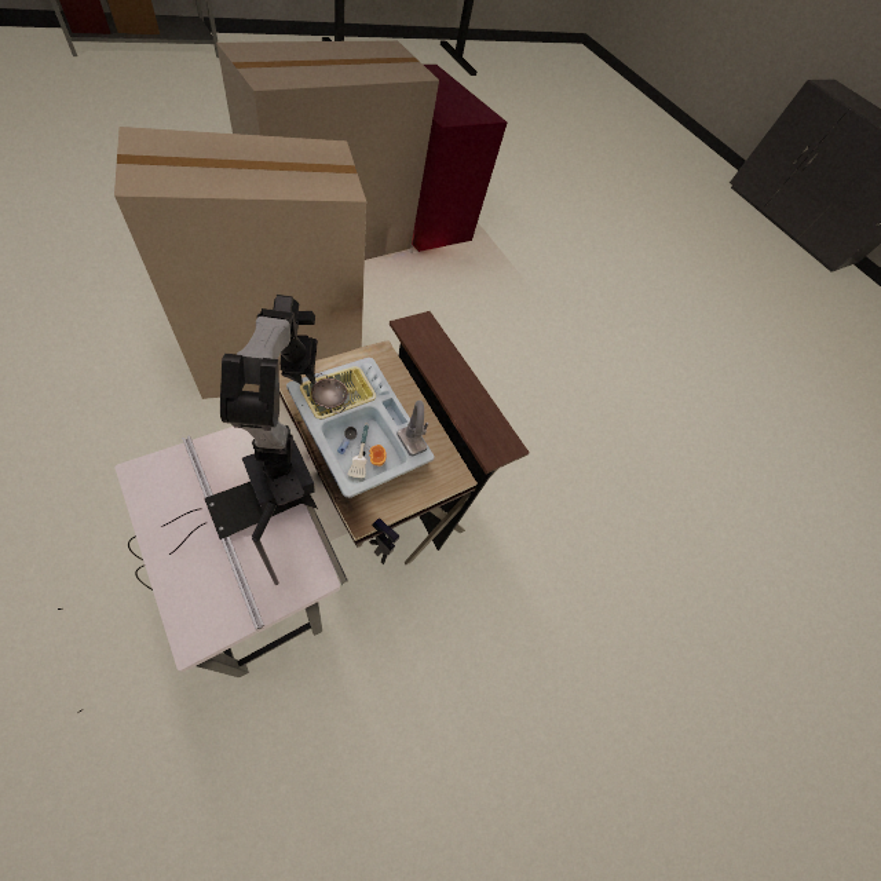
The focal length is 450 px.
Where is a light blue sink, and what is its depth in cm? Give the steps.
Position in the image: (386, 409)
Endpoints: (315, 442), (400, 403)
Apparent span = sqrt((400 - 315)^2 + (442 - 403)^2) = 94 px
Real span ≈ 26.8 cm
Distance = focal length * real span / apparent span = 450 * 26.8 / 94 = 128.3 cm
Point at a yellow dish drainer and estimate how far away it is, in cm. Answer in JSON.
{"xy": [362, 388], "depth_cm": 128.9}
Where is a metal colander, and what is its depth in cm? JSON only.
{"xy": [335, 395], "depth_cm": 128.9}
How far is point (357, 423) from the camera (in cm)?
129.8
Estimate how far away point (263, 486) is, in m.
1.134
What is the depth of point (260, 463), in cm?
114.4
